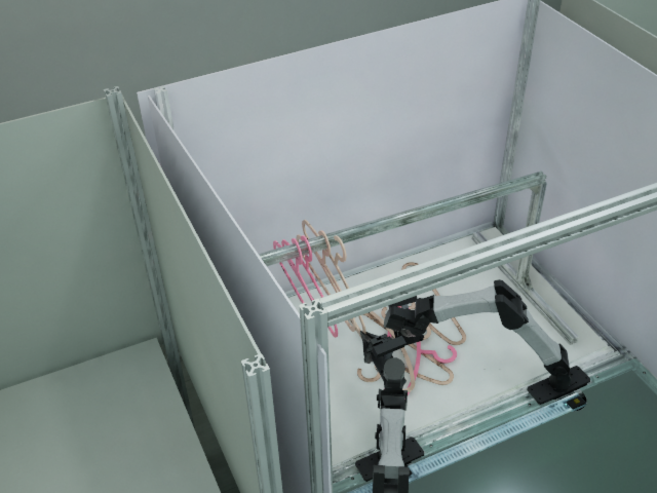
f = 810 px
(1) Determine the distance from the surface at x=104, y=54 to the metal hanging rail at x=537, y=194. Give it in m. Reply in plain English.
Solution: About 1.81 m, straight-line.
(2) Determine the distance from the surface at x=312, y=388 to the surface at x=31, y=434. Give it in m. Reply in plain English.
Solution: About 1.29 m, straight-line.
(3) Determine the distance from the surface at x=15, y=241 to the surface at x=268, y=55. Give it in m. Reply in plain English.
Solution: About 1.66 m, straight-line.
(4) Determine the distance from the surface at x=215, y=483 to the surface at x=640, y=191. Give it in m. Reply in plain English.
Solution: About 1.41 m, straight-line.
